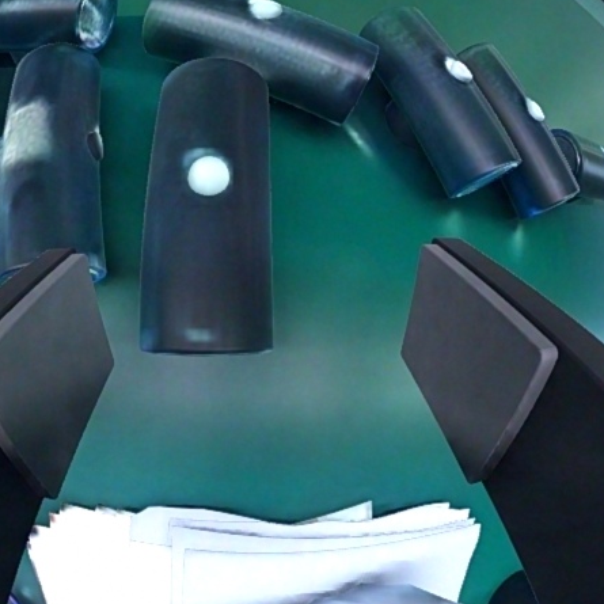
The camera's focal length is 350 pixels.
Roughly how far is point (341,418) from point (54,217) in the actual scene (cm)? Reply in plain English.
Approximately 14.9 centimeters.

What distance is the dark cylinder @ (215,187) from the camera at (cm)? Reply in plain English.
About 9.9 centimeters from the camera.

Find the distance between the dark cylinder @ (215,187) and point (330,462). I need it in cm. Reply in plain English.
The distance is about 13.3 centimeters.

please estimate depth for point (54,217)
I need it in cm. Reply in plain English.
It's about 9.6 centimeters away.

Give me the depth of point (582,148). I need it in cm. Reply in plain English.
Estimated at 16.7 centimeters.

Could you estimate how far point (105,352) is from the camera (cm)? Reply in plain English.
I'd estimate 6.4 centimeters.

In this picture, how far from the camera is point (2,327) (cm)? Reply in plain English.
Maybe 3.3 centimeters.

